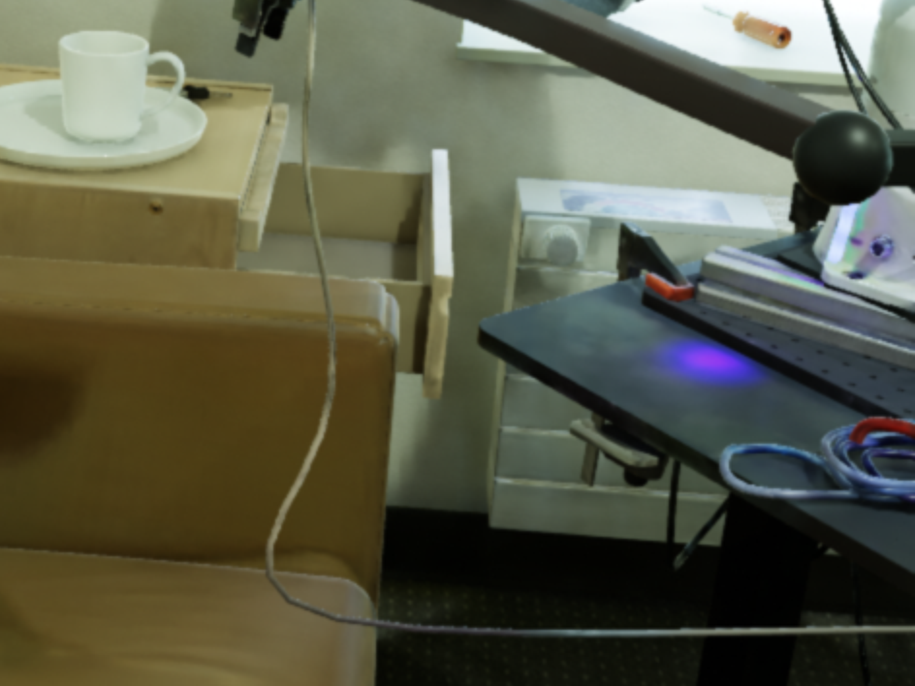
[request] The screwdriver at <764, 33> is how far from the camera? No need to be exact.
[reply] 214 cm
[request] Give me the depth of the white plate at <39, 119>. No need to be exact.
[reply] 183 cm
[request] Please work out how wide the white mug at <90, 109> is. No need to be exact.
[reply] 12 cm
